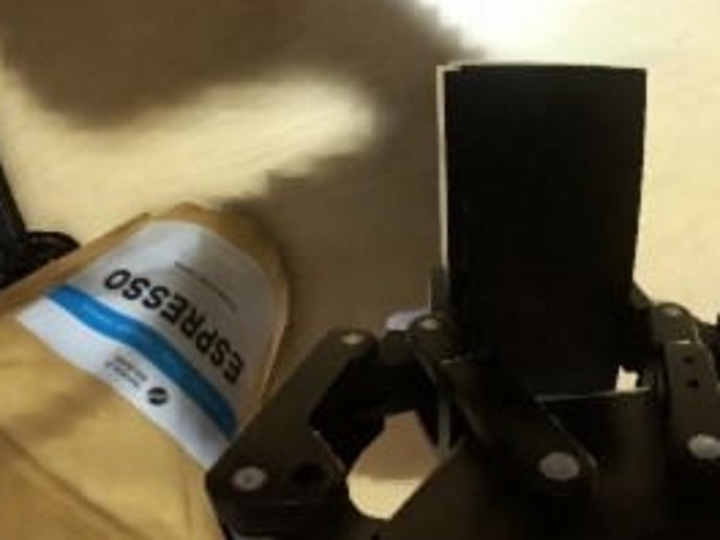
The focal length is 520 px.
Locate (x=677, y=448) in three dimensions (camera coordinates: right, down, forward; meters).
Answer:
(0.049, 0.029, 0.068)

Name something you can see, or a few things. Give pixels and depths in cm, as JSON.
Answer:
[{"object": "brown coffee bag", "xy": [39, 435], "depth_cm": 16.6}]

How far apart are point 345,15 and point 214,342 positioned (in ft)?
0.606

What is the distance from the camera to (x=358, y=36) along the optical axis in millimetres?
264

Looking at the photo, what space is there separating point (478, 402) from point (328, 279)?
0.786 feet

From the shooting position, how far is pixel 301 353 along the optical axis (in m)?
0.346

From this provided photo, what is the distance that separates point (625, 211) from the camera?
11.9 cm

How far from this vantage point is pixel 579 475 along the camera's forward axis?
2.64 inches

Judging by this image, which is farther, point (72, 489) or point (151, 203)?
point (151, 203)

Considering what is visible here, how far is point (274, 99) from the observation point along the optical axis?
0.924ft

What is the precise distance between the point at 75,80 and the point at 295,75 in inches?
5.94

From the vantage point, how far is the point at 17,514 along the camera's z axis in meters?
0.140

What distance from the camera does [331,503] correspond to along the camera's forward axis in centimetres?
7.6

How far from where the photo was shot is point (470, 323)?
136 millimetres

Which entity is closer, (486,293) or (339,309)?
(486,293)

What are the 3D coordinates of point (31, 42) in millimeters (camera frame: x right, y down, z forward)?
(-226, -146, 277)

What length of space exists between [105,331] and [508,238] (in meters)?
0.175

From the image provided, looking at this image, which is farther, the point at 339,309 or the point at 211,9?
the point at 339,309
